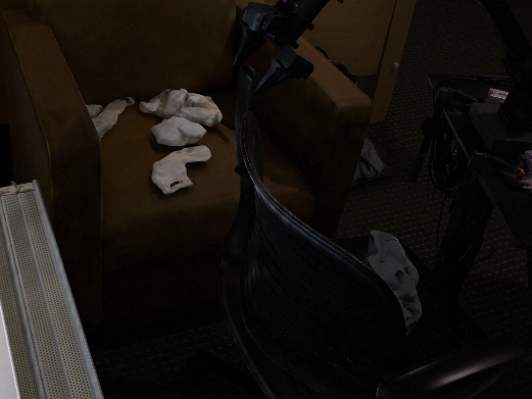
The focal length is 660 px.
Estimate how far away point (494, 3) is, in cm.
116.0
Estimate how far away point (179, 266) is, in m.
1.637
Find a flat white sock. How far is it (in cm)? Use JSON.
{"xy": [168, 183], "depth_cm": 159.4}
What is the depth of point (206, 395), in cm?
165.5
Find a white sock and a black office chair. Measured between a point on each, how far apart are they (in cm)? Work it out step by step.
White sock: at (182, 134), depth ≈ 172.1 cm
Black office chair: at (257, 243), depth ≈ 115.5 cm
Difference across the image ≈ 24.7 cm
Depth difference = 172.1 - 115.5 = 56.6 cm
Distance = sqrt(difference across the image^2 + depth difference^2) = sqrt(24.7^2 + 56.6^2) = 61.8 cm
